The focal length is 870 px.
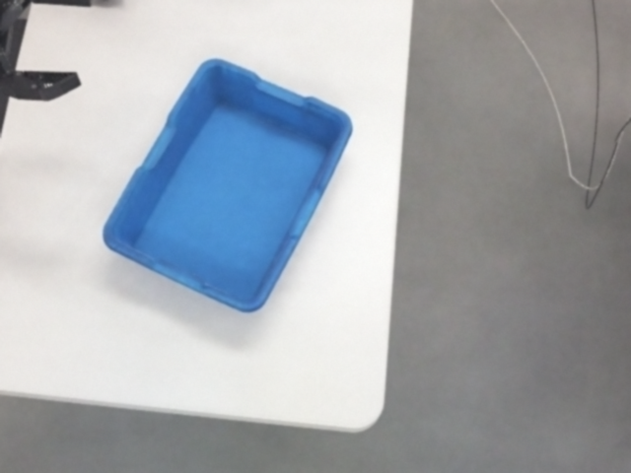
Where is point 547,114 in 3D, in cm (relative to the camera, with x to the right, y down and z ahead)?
(58.2, -30.5, 217.6)

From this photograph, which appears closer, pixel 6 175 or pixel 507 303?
pixel 6 175

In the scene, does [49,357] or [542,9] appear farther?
[542,9]

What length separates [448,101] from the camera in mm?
2182

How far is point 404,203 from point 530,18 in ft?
2.08

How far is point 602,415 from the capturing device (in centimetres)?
192.2

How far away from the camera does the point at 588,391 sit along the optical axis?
6.361ft

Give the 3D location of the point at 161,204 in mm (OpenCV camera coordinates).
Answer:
(-220, -46, 1241)

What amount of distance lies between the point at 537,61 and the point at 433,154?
1.271 ft

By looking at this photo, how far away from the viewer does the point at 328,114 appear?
1.22 m

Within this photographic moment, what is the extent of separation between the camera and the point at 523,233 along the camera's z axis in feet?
6.78

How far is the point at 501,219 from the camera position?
207.6 centimetres

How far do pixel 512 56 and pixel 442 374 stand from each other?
854 mm

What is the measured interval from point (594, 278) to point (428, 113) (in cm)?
56.5

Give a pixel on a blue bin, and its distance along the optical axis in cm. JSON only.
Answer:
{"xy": [209, 150], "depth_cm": 127.2}

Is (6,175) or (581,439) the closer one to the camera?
(6,175)

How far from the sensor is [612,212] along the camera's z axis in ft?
6.86

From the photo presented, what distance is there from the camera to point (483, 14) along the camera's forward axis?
2273mm
